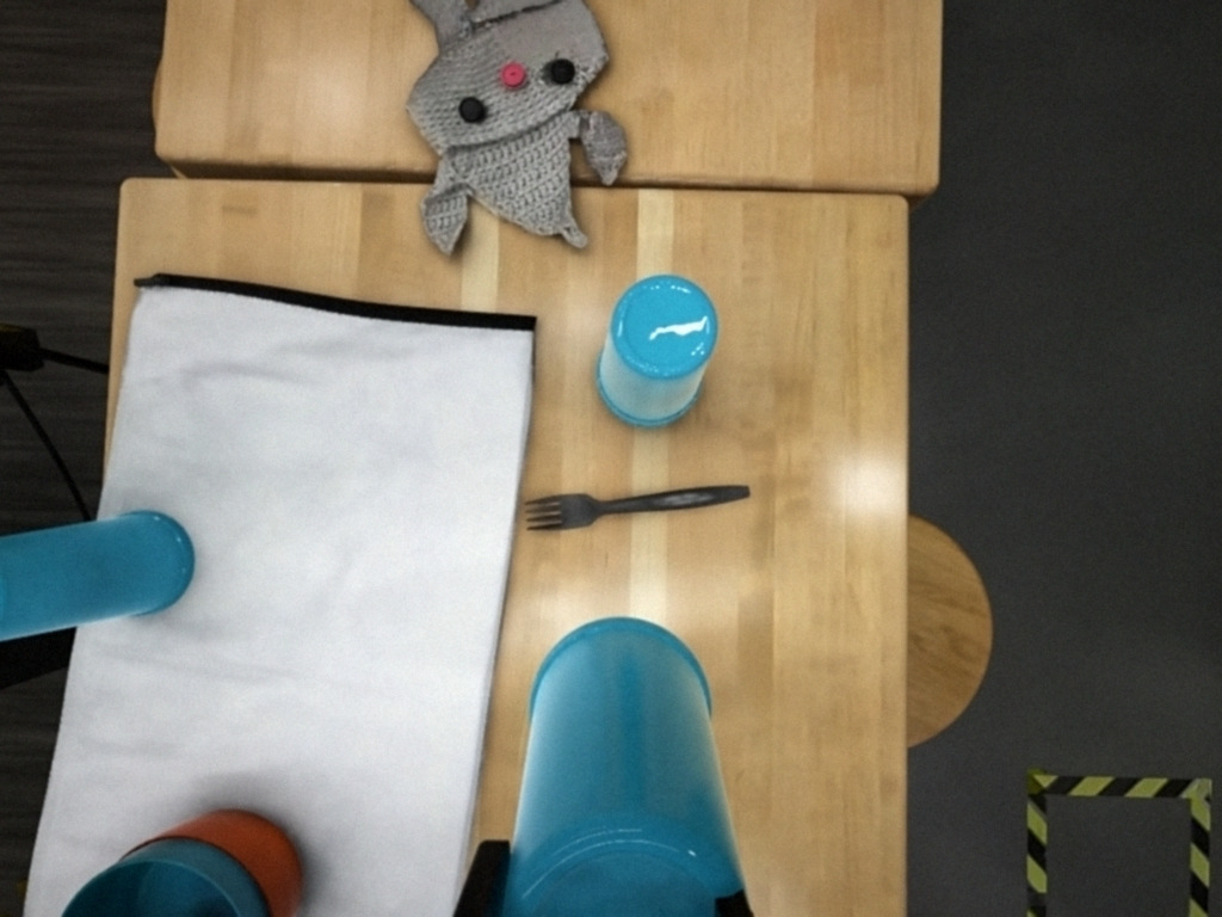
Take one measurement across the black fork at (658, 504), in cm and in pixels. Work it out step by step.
True size ≈ 13.3 cm
Opposite edges: (561, 512), (741, 499)
Apparent size = sqrt((741 - 561)^2 + (512 - 499)^2) = 180 px
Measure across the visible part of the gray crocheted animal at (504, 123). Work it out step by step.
True size ≈ 14.1 cm
Opposite edges: (419, 129), (610, 116)
Apparent size = sqrt((610 - 419)^2 + (129 - 116)^2) = 191 px
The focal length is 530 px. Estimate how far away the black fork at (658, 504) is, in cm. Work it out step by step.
Depth = focal length * true size / apparent size = 530 * 13.3 / 180 = 39.2 cm
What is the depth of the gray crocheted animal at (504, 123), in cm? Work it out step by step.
Depth = focal length * true size / apparent size = 530 * 14.1 / 191 = 39.1 cm
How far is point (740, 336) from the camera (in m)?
0.396
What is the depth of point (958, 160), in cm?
141.9
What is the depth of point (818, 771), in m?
0.383
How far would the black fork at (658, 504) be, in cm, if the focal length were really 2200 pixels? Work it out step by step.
Depth = focal length * true size / apparent size = 2200 * 13.3 / 180 = 162.6 cm
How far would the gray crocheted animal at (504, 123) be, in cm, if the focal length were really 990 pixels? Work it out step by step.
Depth = focal length * true size / apparent size = 990 * 14.1 / 191 = 73.1 cm
